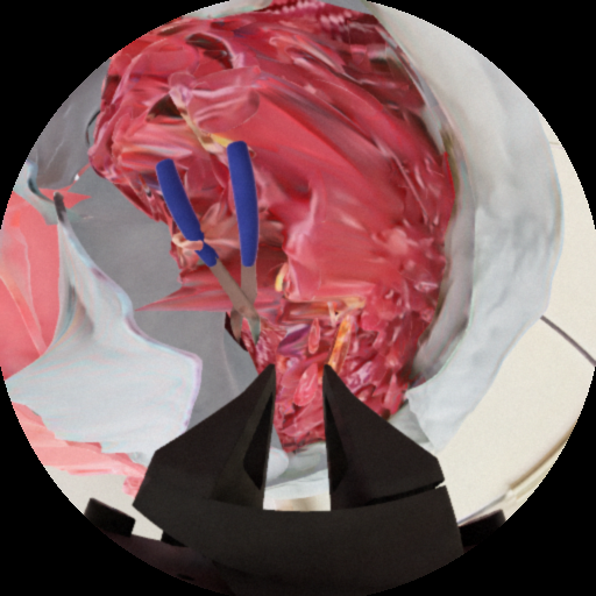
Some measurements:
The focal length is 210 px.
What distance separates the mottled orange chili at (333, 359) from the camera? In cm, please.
24.1 cm.
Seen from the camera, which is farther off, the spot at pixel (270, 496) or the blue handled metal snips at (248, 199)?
The spot at pixel (270, 496).
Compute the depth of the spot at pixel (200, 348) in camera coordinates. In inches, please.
9.0 in.
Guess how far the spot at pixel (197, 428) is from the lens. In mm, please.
46 mm.
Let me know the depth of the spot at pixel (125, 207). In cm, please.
13.3 cm.
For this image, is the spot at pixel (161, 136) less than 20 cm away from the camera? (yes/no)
Yes.
